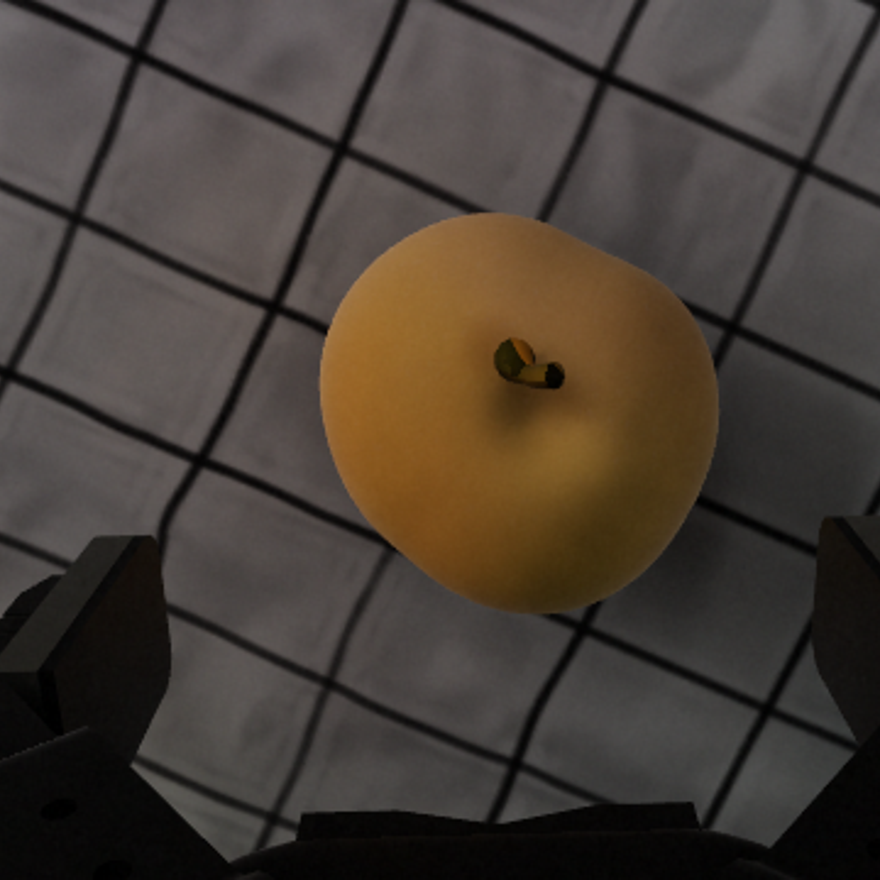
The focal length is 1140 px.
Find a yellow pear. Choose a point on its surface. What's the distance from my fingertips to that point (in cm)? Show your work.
Where the fingertips would meet: at (489, 573), depth ~ 15.5 cm
Yellow pear: at (465, 380), depth ~ 18.7 cm
Ahead = object depth - fingertip depth = 18.7 - 15.5 = 3.2 cm
Right of the fingertips ~ -0.4 cm
Down from the fingertips ~ -2.8 cm
Straight-line distance = sqrt(ahead**2 + right**2 + down**2) = sqrt(3.2**2 + (-0.4)**2 + (-2.8)**2) = 4.3 cm
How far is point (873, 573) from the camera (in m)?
0.127
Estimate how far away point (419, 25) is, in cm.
25.0
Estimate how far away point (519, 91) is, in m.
0.251
